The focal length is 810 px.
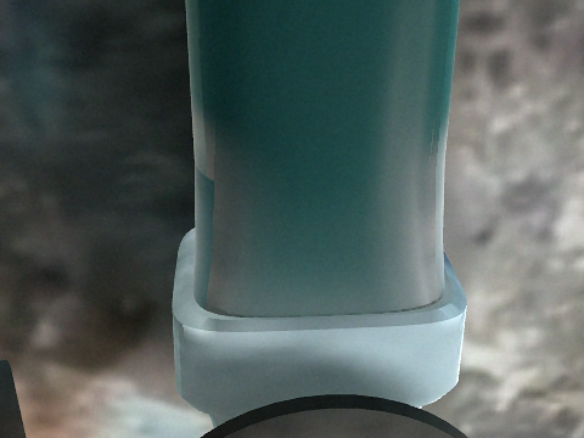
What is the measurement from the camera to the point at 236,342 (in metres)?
0.165

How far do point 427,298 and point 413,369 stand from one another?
0.056ft

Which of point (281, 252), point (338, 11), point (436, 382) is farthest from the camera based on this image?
point (436, 382)

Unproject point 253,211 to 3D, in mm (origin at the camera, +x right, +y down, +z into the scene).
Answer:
(-7, -1, 153)

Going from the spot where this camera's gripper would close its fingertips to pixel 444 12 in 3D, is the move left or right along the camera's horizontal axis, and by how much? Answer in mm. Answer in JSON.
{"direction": "right", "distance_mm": 24}

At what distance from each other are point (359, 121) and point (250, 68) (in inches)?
0.84

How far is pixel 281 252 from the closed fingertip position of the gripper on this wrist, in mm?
29

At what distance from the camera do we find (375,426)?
0.162 m

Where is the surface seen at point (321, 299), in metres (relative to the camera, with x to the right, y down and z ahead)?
(0.006, 0.016, 0.163)

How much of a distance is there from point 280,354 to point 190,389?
2.3cm

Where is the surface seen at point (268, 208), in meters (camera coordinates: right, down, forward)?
(-0.004, -0.002, 0.152)

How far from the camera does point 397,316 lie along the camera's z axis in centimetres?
16.6

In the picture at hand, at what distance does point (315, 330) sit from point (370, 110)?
0.048 metres

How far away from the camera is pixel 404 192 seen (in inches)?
6.04

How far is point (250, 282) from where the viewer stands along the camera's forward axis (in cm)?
16.0

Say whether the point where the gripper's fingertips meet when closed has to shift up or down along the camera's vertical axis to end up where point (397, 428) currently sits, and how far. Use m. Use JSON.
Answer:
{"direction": "down", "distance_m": 0.021}

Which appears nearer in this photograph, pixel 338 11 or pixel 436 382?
pixel 338 11

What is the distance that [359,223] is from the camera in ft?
0.504

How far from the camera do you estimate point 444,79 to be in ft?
0.489

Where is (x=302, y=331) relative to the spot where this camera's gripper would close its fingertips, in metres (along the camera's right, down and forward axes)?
(-0.001, 0.001, 0.033)

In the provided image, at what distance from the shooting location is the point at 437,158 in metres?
0.156

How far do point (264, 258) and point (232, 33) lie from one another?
44mm

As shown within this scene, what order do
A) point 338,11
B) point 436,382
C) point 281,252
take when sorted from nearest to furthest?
point 338,11 → point 281,252 → point 436,382

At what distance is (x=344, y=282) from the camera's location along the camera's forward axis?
161mm

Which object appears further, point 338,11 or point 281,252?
point 281,252

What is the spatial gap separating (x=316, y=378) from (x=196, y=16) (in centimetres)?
7.9

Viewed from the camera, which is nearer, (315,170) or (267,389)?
(315,170)
